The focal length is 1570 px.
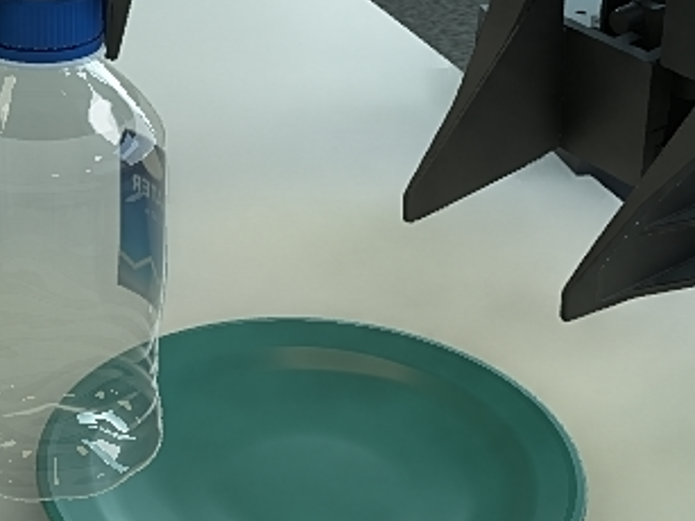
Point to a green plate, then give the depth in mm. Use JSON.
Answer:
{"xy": [268, 438], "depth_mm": 520}

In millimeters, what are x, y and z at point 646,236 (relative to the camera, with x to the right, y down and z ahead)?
(95, -8, 500)

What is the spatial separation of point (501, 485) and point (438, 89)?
356mm

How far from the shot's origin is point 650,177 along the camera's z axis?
49.0 centimetres

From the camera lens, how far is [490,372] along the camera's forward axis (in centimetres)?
54.5

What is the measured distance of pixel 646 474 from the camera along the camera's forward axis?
0.52m

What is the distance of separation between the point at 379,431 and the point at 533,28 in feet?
0.49

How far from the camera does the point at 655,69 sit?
0.54m

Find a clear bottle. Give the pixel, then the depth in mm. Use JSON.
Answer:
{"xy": [39, 388], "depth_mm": 396}

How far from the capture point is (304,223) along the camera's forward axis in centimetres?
67.0

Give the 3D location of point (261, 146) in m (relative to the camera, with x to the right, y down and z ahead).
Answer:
(-0.040, -0.053, 0.736)

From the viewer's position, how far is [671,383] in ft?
1.89

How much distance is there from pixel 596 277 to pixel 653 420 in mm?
85

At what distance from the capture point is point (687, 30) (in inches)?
20.46

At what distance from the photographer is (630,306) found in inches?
24.66
